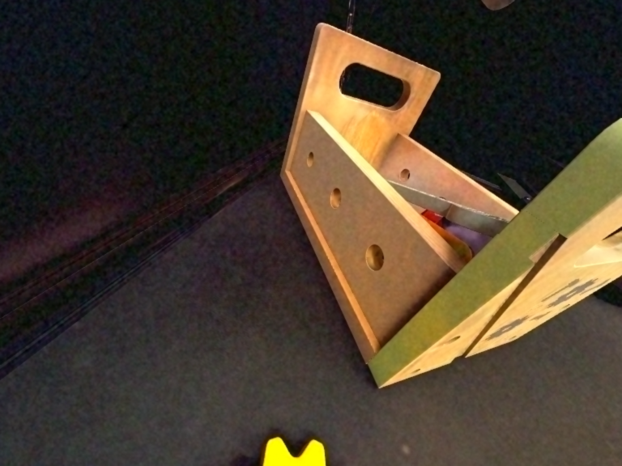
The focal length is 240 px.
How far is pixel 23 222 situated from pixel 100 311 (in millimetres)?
46

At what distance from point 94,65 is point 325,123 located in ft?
0.458

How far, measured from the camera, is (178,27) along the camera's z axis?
0.388 ft

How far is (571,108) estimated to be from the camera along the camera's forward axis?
39.1 centimetres

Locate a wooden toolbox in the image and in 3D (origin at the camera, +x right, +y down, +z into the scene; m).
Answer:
[338, 171], at (0.018, -0.041, 0.162)

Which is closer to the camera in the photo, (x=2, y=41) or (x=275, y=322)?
(x=2, y=41)

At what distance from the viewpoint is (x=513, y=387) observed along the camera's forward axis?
14.7cm

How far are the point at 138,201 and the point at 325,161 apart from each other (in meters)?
0.124

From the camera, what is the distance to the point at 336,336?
0.136 m

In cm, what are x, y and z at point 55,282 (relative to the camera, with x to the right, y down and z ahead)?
(-10.7, 2.1, 10.1)

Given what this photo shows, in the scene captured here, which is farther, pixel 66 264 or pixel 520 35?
pixel 520 35

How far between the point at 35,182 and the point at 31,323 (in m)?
0.052

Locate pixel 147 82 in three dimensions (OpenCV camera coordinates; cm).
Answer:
(-7.8, -7.2, 11.6)

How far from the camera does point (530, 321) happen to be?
0.447ft

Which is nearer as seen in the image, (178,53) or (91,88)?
(91,88)

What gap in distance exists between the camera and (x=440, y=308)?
0.292 ft

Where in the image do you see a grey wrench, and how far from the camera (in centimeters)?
(469, 218), 13.3 centimeters

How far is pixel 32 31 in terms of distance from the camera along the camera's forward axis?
2.94 inches

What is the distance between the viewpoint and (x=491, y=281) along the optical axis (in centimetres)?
7.4
